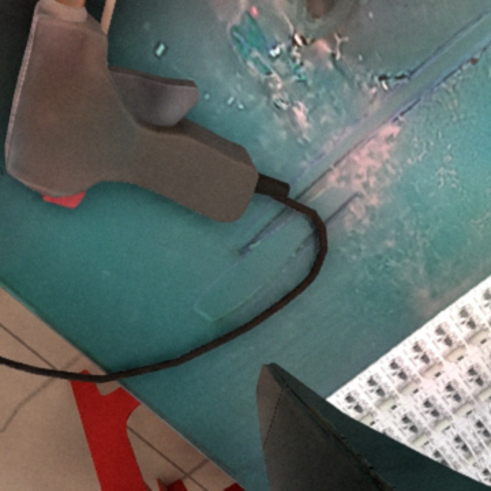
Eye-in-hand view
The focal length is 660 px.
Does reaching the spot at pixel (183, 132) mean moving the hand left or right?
From what I can see, right.
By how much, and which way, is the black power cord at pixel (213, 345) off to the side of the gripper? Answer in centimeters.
It's 4cm right.
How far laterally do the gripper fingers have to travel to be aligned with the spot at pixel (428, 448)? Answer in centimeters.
I'd say 20cm right.
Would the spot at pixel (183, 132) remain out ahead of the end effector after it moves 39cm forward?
No.
